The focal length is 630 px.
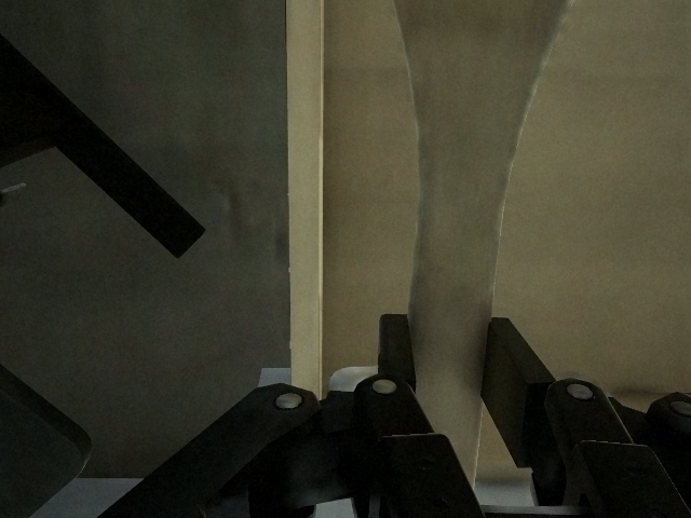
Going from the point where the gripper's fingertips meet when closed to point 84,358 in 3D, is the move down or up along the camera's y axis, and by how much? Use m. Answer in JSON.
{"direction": "down", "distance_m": 0.175}

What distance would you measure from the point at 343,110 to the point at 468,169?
0.211 meters

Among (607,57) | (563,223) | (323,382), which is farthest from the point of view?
(323,382)

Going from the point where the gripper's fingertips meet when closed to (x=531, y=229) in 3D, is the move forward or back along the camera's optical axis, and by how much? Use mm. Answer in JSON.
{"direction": "forward", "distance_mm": 201}

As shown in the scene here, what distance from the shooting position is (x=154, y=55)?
105.5cm

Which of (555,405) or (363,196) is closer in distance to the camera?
(555,405)

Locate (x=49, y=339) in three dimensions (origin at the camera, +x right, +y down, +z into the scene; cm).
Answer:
(-58.3, 15.8, 123.0)

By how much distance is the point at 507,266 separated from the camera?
38.0cm

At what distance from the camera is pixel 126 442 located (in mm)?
1314

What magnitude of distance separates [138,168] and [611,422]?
40.59 inches

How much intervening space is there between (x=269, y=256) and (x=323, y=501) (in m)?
1.066

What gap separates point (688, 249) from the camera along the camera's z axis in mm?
378

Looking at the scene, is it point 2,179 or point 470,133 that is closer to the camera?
point 470,133

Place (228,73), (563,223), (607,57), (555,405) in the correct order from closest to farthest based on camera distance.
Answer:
(555,405), (607,57), (563,223), (228,73)

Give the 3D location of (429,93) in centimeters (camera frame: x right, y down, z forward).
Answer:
(1.9, -3.8, 14.2)

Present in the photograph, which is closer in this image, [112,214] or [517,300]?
[517,300]

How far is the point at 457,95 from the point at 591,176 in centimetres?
24.9

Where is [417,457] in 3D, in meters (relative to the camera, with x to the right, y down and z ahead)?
(0.011, 0.031, 0.096)

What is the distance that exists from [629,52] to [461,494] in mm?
321

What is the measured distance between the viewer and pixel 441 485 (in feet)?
0.297

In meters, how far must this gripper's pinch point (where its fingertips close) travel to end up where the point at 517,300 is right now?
0.231

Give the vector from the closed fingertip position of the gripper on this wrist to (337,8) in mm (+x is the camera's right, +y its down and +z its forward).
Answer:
(-31, -156, 159)

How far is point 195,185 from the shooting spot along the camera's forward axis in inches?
44.51

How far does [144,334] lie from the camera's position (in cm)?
122.9

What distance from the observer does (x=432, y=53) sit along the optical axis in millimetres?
140

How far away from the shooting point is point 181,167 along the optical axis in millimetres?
1120
